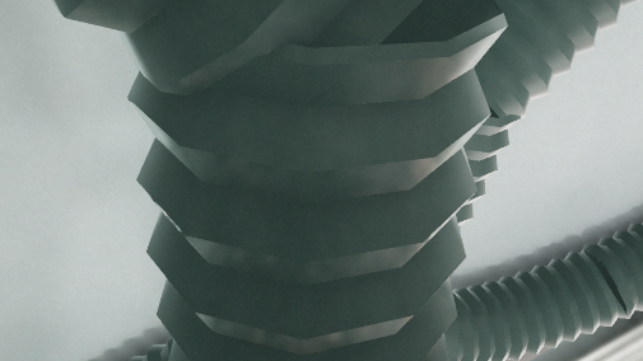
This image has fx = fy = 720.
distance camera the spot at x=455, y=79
6.5 cm
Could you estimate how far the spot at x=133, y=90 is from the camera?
6.8 cm
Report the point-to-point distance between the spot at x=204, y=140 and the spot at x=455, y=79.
2.3 cm
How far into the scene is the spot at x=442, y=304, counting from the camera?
8.2 cm
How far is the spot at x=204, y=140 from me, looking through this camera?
6.0 cm
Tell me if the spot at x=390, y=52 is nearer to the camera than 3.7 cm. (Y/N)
N
